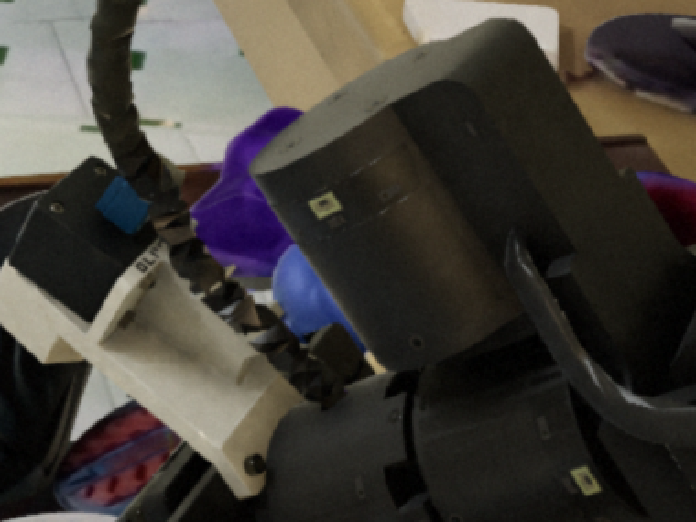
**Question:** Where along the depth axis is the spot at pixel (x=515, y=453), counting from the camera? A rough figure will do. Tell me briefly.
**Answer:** Around 40 centimeters.

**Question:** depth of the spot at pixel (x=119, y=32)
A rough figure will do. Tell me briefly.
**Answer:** 39 centimeters.

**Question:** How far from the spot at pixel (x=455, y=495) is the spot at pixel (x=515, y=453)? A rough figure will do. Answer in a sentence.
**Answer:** I get 2 centimeters.

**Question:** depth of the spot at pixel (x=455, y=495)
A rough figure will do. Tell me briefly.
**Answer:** About 41 centimeters.

